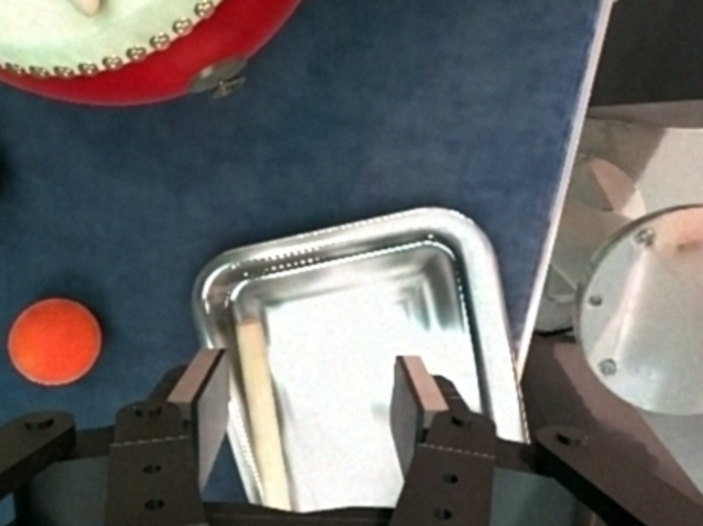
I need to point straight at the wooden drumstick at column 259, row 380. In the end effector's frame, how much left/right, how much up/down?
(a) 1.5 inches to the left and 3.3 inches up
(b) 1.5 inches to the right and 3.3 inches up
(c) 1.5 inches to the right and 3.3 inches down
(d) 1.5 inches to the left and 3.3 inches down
d

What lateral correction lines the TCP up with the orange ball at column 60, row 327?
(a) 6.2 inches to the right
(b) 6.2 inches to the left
b

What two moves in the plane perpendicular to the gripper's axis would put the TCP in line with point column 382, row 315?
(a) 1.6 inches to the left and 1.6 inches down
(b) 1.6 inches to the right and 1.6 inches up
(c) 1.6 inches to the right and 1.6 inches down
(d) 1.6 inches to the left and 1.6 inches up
c

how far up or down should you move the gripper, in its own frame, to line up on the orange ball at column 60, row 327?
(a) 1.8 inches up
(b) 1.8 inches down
b

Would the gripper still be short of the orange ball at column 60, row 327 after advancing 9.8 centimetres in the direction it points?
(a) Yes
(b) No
a

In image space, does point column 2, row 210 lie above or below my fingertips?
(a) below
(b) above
b

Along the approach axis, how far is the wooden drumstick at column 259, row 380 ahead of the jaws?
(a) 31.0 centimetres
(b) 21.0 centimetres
b

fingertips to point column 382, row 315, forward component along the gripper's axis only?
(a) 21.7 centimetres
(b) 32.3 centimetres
a

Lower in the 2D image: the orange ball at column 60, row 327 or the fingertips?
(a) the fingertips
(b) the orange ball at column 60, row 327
a

